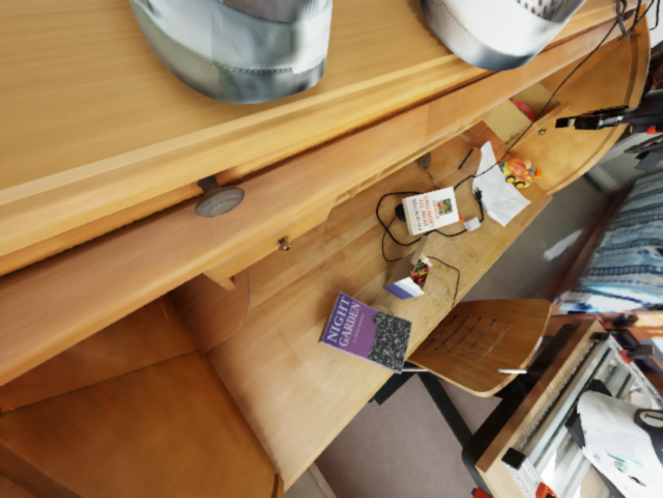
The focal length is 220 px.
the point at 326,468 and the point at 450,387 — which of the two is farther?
the point at 450,387

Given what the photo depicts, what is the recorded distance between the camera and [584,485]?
50.6 cm

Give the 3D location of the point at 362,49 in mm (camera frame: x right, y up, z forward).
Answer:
(21, 138, 150)

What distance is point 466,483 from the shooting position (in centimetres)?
110.0

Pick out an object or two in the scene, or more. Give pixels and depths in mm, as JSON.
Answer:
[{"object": "orange toy car", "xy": [515, 167], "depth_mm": 760}, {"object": "wooden chair", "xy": [467, 349], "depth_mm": 621}, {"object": "white paperback book", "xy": [422, 211], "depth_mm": 613}, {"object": "purple book", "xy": [358, 340], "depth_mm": 424}, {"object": "white paper", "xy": [501, 193], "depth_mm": 769}]

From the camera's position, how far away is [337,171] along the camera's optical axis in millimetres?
175

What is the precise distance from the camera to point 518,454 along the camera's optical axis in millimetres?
473

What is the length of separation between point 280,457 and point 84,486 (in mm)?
364

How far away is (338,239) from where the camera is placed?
0.567 metres

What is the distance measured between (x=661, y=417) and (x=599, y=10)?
0.733 meters

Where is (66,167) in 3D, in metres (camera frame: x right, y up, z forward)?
(-0.099, 0.030, 0.081)

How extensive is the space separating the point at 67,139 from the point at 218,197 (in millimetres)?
55

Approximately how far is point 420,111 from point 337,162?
113 millimetres

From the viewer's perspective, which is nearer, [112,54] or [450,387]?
[112,54]

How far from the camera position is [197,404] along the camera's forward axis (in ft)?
0.948

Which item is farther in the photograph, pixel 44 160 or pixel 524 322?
pixel 524 322

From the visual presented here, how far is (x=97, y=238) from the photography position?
0.373 feet

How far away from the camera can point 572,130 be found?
2.289 ft
